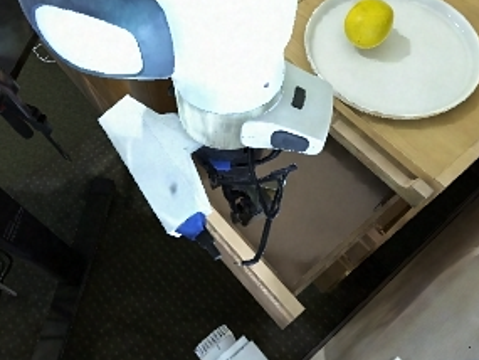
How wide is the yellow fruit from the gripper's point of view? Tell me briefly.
68 mm wide.
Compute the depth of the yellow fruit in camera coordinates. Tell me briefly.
I'd say 545 mm.
